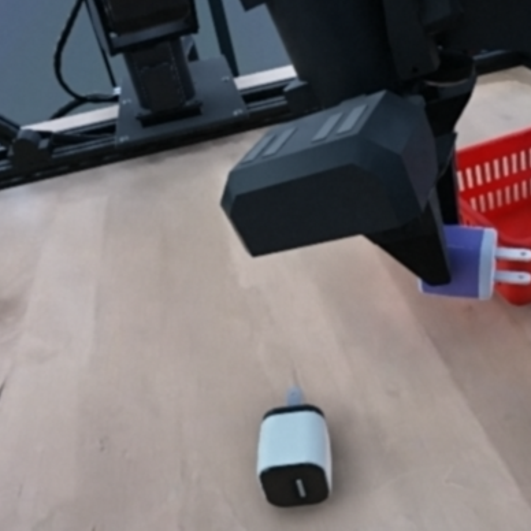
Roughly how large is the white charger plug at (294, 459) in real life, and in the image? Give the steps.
True size ≈ 5.2 cm
Edge pixels: (294, 387), (294, 506)
Size in pixels = 506 - 387 = 119 px
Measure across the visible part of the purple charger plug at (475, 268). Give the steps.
True size ≈ 3.2 cm
Edge pixels: (473, 298), (480, 227)
Size in pixels = √((480 - 473)² + (298 - 227)²) = 71 px
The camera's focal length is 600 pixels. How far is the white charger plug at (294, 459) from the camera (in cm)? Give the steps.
Depth = focal length × true size / size in pixels = 600 × 5.2 / 119 = 26.2 cm
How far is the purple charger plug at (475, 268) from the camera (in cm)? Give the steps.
Depth = focal length × true size / size in pixels = 600 × 3.2 / 71 = 27.0 cm
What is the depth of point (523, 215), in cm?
41.1
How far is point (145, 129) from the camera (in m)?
0.576
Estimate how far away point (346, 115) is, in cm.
18.0
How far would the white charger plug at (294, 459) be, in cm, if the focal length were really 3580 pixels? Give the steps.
Depth = focal length × true size / size in pixels = 3580 × 5.2 / 119 = 156.4 cm
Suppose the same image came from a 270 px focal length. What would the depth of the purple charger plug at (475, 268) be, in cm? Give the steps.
Depth = focal length × true size / size in pixels = 270 × 3.2 / 71 = 12.2 cm
